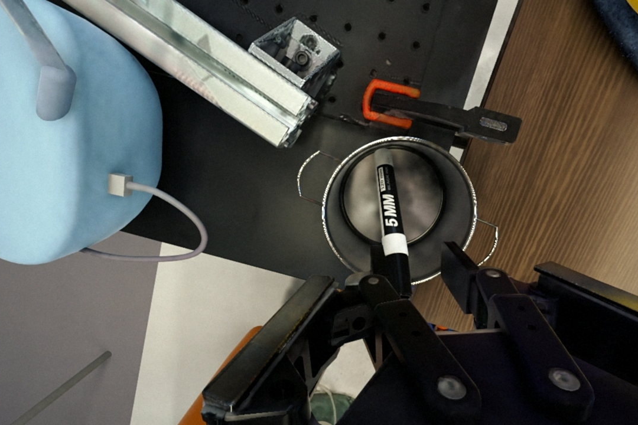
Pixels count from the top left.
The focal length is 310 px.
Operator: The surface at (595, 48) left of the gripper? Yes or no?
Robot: No.
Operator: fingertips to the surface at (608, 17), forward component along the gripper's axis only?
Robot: 11.4 cm in the pointing direction.
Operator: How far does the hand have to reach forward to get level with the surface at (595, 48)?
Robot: Approximately 12.6 cm.
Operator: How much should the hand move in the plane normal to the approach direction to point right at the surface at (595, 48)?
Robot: Move 17.4 cm to the right and 12.9 cm up.
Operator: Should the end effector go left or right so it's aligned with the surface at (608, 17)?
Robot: Hmm, right.
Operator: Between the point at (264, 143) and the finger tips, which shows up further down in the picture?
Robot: The finger tips are further down in the picture.
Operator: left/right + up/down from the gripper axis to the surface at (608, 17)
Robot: Aligning the claw with the surface at (608, 17) in the gripper frame takes 17.0 cm to the right and 14.9 cm up.
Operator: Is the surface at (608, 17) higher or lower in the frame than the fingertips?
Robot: The surface at (608, 17) is higher in the frame.
